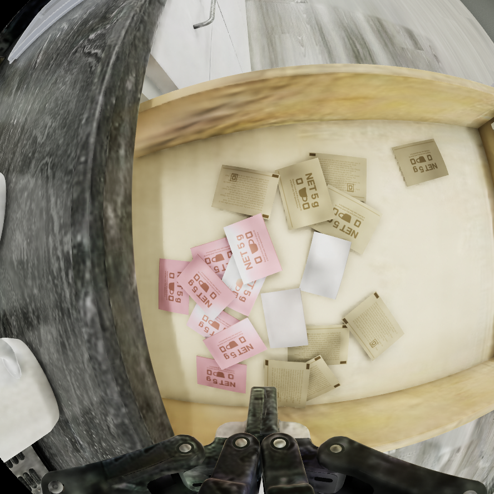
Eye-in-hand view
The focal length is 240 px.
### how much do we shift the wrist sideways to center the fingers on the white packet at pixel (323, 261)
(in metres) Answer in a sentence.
The horizontal offset in the image from the tool tip to the white packet at pixel (323, 261) is 0.053 m to the right.

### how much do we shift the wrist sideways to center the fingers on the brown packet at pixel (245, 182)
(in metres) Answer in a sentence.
Measured sideways from the fingers, the position of the brown packet at pixel (245, 182) is 0.023 m to the left.

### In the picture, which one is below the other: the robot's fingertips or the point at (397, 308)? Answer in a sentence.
The robot's fingertips appear below the point at (397, 308) in the picture.

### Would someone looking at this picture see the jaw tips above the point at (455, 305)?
No.

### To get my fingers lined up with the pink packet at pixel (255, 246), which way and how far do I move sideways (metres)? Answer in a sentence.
For the fingers to line up with the pink packet at pixel (255, 246), the hand should shift 0.012 m to the left.

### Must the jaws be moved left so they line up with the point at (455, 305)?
no

